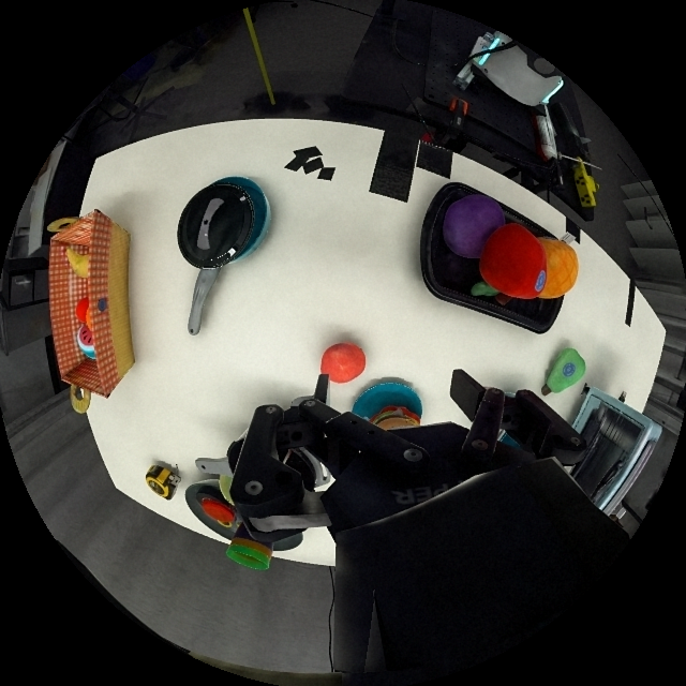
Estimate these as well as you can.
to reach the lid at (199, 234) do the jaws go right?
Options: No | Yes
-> No
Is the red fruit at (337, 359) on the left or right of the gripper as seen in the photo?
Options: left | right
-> left
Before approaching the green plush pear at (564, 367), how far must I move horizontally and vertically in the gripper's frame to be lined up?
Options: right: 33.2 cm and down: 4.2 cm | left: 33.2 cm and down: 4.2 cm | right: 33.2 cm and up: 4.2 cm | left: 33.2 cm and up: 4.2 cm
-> right: 33.2 cm and down: 4.2 cm
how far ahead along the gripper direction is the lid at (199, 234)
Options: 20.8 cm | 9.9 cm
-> 9.9 cm
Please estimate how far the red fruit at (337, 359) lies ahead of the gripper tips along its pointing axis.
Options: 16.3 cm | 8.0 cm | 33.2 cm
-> 8.0 cm
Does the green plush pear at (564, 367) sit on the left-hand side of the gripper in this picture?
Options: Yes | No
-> No
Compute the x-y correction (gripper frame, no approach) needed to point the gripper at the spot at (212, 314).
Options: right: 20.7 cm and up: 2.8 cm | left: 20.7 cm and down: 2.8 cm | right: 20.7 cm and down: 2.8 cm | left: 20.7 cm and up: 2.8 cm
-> left: 20.7 cm and up: 2.8 cm
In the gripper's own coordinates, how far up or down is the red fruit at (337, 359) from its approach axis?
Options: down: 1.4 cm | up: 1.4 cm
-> down: 1.4 cm
